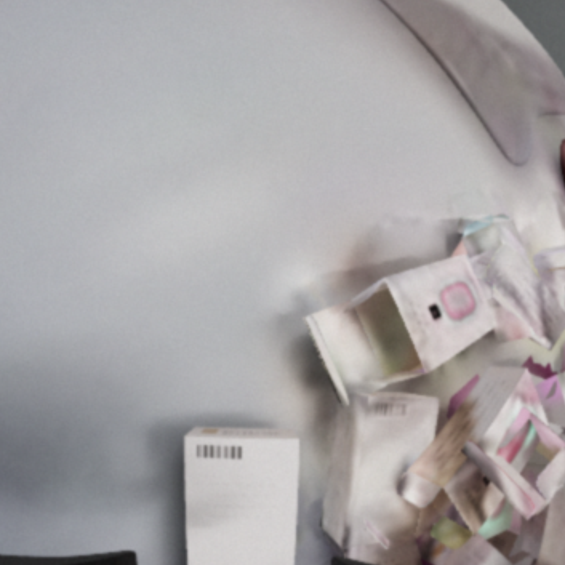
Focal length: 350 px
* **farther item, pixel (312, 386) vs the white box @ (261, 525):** pixel (312, 386)
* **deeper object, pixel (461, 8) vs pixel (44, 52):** pixel (461, 8)
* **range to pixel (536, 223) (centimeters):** 29.6
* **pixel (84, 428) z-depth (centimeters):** 13.9
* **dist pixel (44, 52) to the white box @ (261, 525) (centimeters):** 32.8
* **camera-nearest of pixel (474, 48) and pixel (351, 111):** pixel (351, 111)
